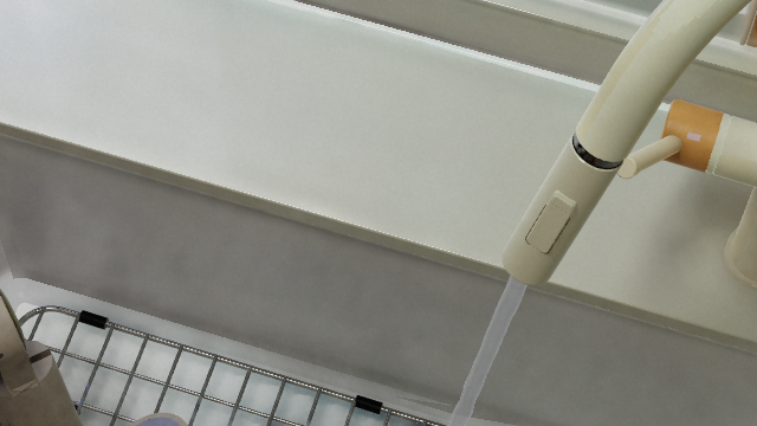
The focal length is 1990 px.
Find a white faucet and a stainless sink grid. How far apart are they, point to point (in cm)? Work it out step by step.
White faucet: pixel (665, 55), depth ≈ 87.6 cm
Stainless sink grid: pixel (371, 405), depth ≈ 146.6 cm
Difference in the image plane ≈ 24.8 cm
Depth difference = 146.6 - 87.6 = 59.0 cm
Distance = √(difference in the image plane² + depth difference²) = √(24.8² + 59.0²) = 64.0 cm
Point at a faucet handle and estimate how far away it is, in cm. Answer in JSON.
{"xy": [701, 123], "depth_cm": 117.4}
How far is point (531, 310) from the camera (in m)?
1.32
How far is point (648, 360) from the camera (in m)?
1.33
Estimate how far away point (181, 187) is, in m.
1.32
